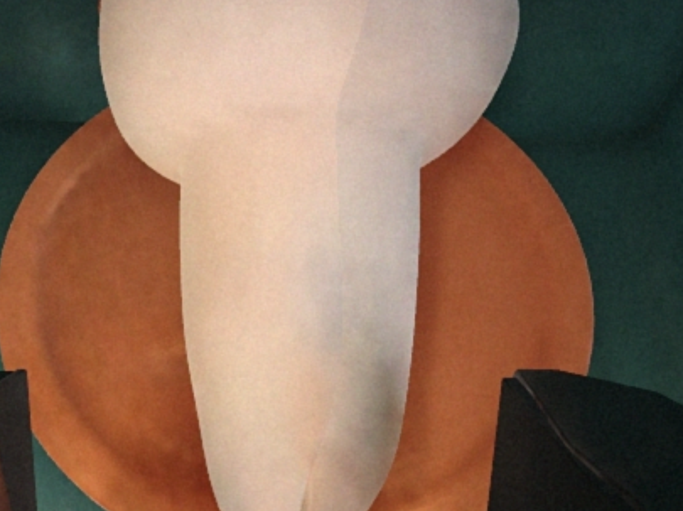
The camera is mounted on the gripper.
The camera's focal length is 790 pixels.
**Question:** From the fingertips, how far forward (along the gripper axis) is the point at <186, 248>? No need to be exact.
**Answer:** about 1 inch

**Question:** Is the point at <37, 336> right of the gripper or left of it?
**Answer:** left

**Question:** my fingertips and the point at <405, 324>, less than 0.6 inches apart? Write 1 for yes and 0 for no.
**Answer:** 0

